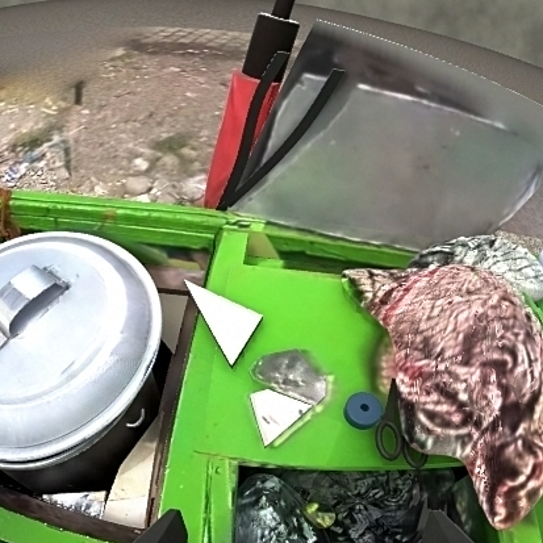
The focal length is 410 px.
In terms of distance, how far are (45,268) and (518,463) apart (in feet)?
1.486

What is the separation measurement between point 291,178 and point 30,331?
0.346 metres

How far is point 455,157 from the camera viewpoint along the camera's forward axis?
49.7cm

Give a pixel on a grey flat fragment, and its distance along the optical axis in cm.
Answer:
(296, 379), 33.6 cm

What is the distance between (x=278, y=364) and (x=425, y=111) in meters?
0.375

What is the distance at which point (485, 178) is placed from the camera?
1.664ft

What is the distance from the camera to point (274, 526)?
28.0cm

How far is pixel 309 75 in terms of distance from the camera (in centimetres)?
45.9

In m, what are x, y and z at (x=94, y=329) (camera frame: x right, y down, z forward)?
(-0.153, 0.050, 0.324)

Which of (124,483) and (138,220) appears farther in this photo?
(138,220)

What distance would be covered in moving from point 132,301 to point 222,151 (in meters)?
0.254

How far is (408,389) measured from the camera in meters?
0.300

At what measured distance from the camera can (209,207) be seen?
1.909ft

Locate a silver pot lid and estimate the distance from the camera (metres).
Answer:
(37,393), 0.274 metres

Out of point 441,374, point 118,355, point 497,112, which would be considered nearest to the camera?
point 441,374

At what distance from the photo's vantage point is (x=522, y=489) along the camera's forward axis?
0.783ft

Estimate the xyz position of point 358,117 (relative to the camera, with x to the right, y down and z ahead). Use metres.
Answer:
(0.107, -0.194, 0.478)

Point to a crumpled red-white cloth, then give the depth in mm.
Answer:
(475, 343), 297 mm

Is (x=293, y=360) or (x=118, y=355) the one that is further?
(x=293, y=360)

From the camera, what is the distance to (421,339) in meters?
0.318
